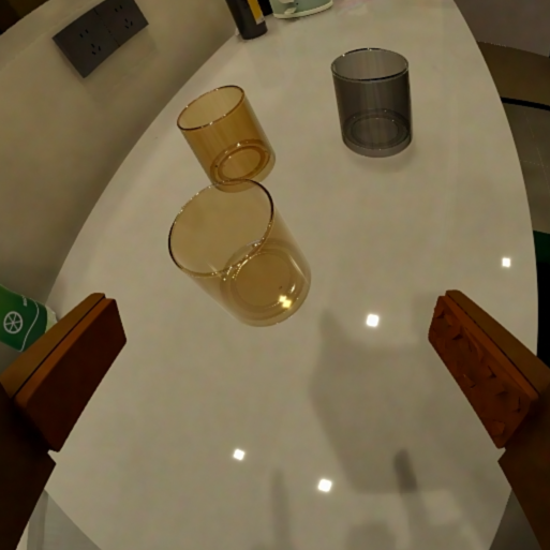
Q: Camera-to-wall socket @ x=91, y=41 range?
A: 29.8 cm
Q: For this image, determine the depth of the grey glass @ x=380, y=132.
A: 24.2 cm
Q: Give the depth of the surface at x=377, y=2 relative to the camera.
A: 50.3 cm
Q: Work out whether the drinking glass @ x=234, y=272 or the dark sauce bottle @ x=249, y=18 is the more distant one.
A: the dark sauce bottle
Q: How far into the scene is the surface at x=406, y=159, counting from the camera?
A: 26.4 cm
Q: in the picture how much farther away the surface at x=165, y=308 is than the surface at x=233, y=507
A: 9.6 cm
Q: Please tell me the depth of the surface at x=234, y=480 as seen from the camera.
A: 18.7 cm
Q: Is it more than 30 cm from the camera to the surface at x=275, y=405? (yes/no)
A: no
